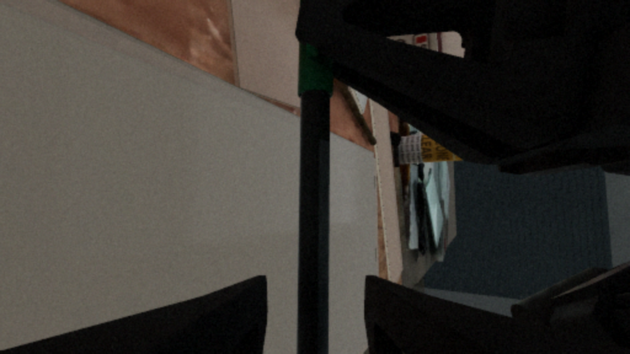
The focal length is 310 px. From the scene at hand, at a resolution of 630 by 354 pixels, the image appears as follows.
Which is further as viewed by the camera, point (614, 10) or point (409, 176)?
point (409, 176)

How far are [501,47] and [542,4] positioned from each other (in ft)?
0.042

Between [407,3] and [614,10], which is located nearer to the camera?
[614,10]

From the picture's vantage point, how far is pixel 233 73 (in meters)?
0.193

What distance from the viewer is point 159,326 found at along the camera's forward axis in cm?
4.0

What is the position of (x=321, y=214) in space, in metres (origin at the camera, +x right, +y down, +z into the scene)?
(0.002, 0.012, 0.097)

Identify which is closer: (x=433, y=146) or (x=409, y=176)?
(x=433, y=146)

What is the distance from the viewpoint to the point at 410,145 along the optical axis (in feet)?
1.704

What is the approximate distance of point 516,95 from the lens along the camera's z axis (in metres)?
0.071

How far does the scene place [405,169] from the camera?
0.562 metres

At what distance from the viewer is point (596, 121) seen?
6.3 cm

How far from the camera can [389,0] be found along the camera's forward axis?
96 millimetres

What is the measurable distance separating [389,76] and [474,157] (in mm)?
49

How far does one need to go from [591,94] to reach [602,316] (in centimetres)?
21.1

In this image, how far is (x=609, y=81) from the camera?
2.40 inches

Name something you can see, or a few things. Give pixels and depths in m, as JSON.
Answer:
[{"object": "long flat beige strip", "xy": [384, 145], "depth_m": 0.476}, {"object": "pale green pane", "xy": [434, 216], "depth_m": 0.730}, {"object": "marker pen", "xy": [307, 289], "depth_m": 0.095}, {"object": "glass cutter", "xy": [363, 125], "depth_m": 0.387}, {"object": "green pen cap", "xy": [315, 64], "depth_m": 0.100}]

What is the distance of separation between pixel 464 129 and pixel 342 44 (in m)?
0.051

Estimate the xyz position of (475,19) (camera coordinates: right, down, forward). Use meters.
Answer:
(0.057, -0.056, 0.109)
